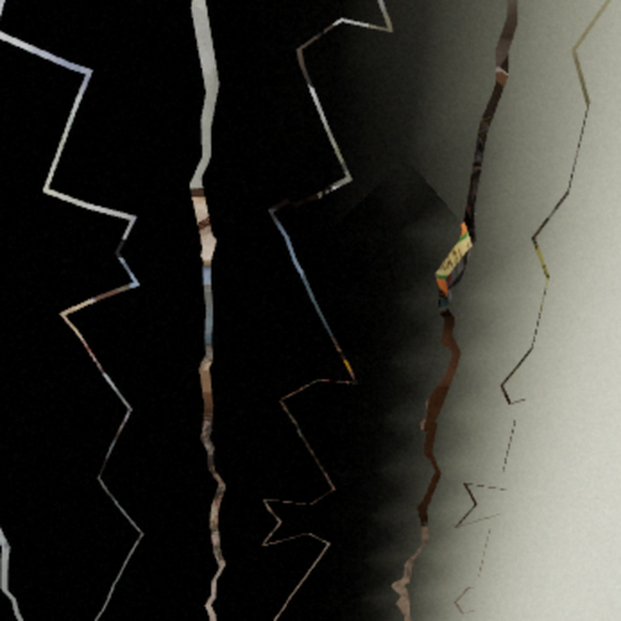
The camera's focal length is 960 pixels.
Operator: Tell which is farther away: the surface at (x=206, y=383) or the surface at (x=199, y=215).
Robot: the surface at (x=206, y=383)
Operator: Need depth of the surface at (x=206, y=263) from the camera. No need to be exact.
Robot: 2.2m
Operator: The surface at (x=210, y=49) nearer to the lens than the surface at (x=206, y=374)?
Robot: yes
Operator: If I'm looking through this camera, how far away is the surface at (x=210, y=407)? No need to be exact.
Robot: 2.9m
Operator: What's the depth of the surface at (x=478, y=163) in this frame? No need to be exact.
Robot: 2.9m
